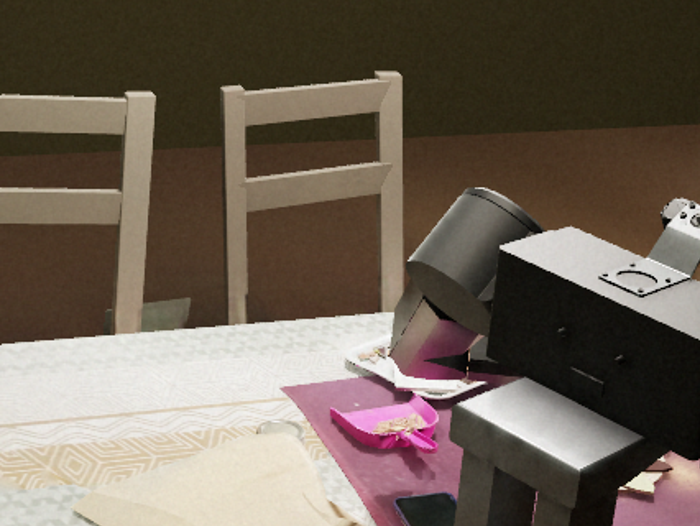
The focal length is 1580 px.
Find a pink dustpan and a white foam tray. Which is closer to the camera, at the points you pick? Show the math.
Pink dustpan: at (423, 441), depth ~ 211.4 cm
White foam tray: at (352, 354), depth ~ 234.3 cm
Compare the depths: 211.4 < 234.3
Answer: pink dustpan
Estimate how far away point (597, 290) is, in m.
1.451
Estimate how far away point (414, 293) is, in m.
1.773
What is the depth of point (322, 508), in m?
1.866
